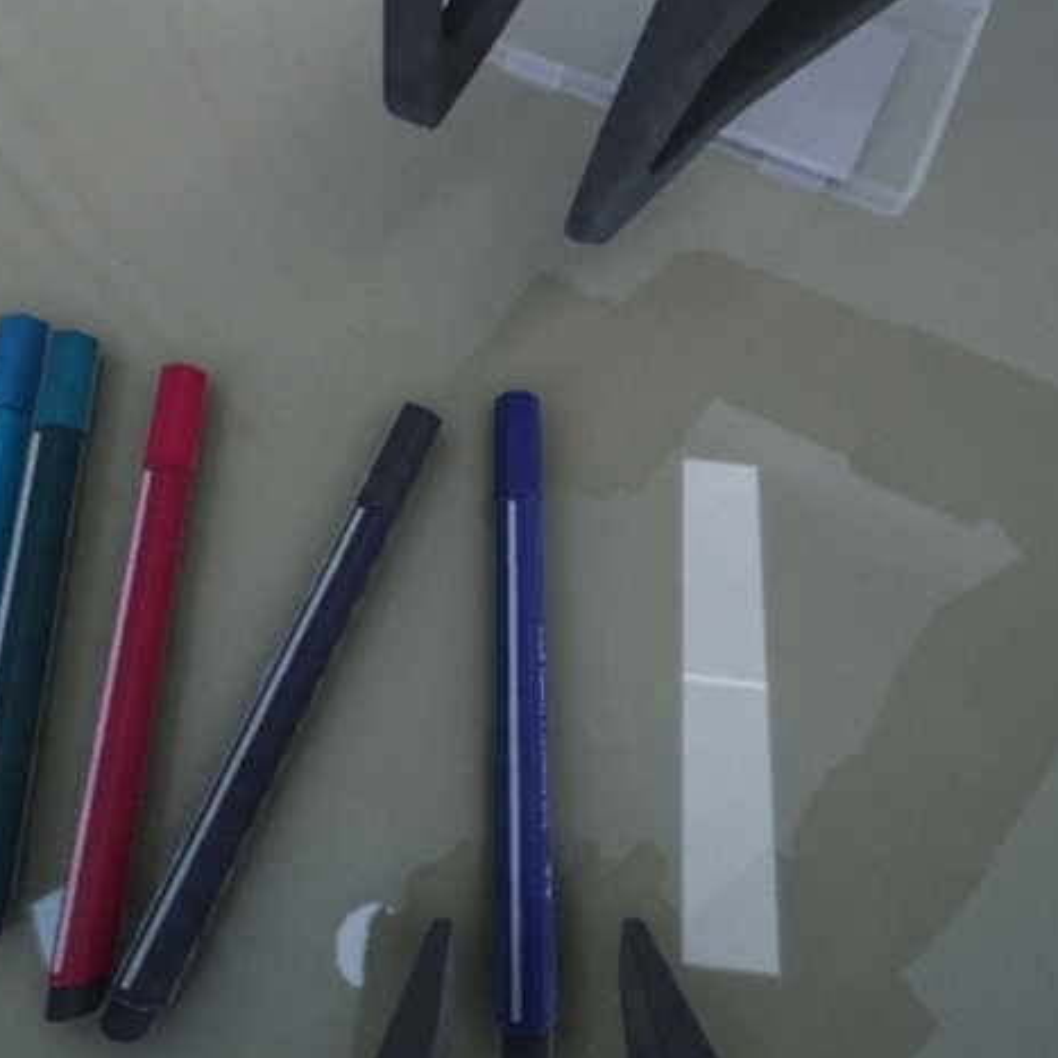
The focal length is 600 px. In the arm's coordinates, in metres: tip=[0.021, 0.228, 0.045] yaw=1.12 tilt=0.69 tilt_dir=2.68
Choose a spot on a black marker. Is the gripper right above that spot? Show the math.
Black marker: pixel (261, 751)
Where the gripper would land: (533, 917)
Offset right in the picture ≈ -0.053 m
Offset up in the picture ≈ 0.028 m
Picture right, in the arm's axes = (cos(yaw), sin(yaw)) = (cos(1.12), sin(1.12)) = (0.436, 0.900)
Picture up, in the arm's axes = (-sin(yaw), cos(yaw)) = (-0.900, 0.436)
Move = offset right * picture right + offset up * picture up = -0.053 * (0.436, 0.900) + 0.028 * (-0.900, 0.436) = (-0.048, -0.035) m
Goal = tip + move = (0.021, 0.228) + (-0.048, -0.035) = (-0.027, 0.193) m
Distance to move = sqrt((-0.048)^2 + (-0.035)^2) = 0.059 m
Lined up (within 0.02 m)? 0.059 >= 0.02, so no
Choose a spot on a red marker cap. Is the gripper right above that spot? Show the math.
Red marker cap: pixel (180, 451)
Where the gripper would land: (533, 917)
Offset right in the picture ≈ -0.082 m
Offset up in the picture ≈ 0.091 m
Picture right, in the arm's axes = (cos(yaw), sin(yaw)) = (cos(1.12), sin(1.12)) = (0.436, 0.900)
Picture up, in the arm's axes = (-sin(yaw), cos(yaw)) = (-0.900, 0.436)
Move = offset right * picture right + offset up * picture up = -0.082 * (0.436, 0.900) + 0.091 * (-0.900, 0.436) = (-0.118, -0.034) m
Goal = tip + move = (0.021, 0.228) + (-0.118, -0.034) = (-0.097, 0.194) m
Distance to move = sqrt((-0.118)^2 + (-0.034)^2) = 0.123 m
Lined up (within 0.02 m)? 0.123 >= 0.02, so no
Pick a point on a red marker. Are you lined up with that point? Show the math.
Red marker: pixel (112, 794)
Where the gripper would land: (533, 917)
Offset right in the picture ≈ -0.081 m
Offset up in the picture ≈ 0.020 m
Picture right, in the arm's axes = (cos(yaw), sin(yaw)) = (cos(1.12), sin(1.12)) = (0.436, 0.900)
Picture up, in the arm's axes = (-sin(yaw), cos(yaw)) = (-0.900, 0.436)
Move = offset right * picture right + offset up * picture up = -0.081 * (0.436, 0.900) + 0.020 * (-0.900, 0.436) = (-0.053, -0.064) m
Goal = tip + move = (0.021, 0.228) + (-0.053, -0.064) = (-0.032, 0.164) m
Distance to move = sqrt((-0.053)^2 + (-0.064)^2) = 0.083 m
Lined up (within 0.02 m)? 0.083 >= 0.02, so no
